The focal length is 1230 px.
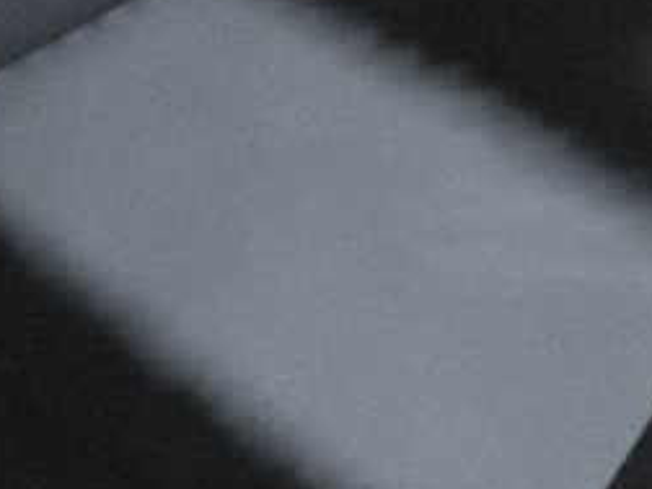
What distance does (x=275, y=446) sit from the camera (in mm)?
335

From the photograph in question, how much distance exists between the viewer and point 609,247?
37.6cm

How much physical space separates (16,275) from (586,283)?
0.174 meters

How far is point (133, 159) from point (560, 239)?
0.481ft

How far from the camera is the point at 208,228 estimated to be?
39.6cm

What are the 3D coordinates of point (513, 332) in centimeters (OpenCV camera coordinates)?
(5.5, 2.6, 35.5)

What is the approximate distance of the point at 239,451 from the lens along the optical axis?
1.098 ft

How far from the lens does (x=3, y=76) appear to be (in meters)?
0.459

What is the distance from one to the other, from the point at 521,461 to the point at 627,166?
0.124m

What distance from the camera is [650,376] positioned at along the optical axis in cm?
34.0

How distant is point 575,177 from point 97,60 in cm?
18.4

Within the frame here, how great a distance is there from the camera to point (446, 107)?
0.430 meters

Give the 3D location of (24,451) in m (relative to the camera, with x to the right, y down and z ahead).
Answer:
(-0.080, 0.055, 0.341)

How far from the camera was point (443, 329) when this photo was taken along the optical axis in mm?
358

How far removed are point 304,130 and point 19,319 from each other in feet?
0.377

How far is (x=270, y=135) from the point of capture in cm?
42.5

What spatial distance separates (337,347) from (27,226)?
114 mm

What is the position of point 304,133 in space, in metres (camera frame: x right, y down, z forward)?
(-0.007, -0.038, 0.425)
